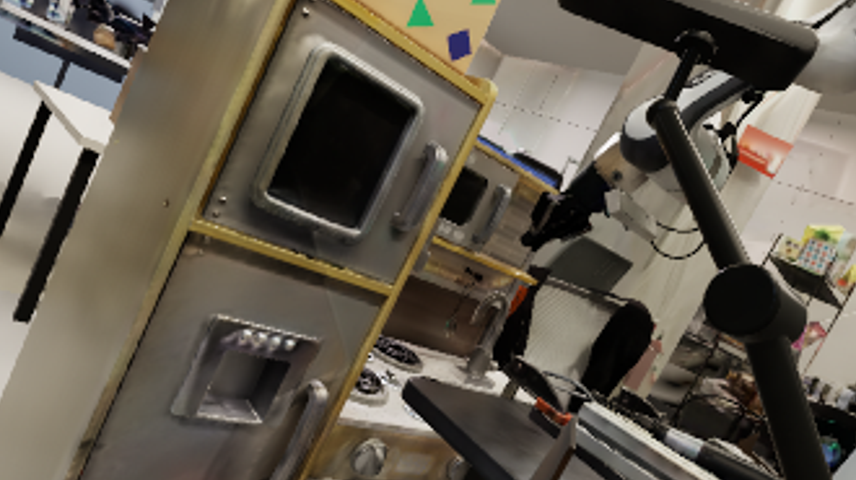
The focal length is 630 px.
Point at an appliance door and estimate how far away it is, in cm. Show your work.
Position in the image: (354, 141)
Opposite edges: (299, 251), (391, 44)
Apparent span = sqrt((391 - 299)^2 + (251 - 44)^2) = 227 px
Physical span: about 23.9 cm
Distance from the camera = focal length * physical span / apparent span = 630 * 23.9 / 227 = 66.3 cm
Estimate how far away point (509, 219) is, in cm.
135.4
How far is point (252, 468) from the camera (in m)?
0.780
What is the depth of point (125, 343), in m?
0.625
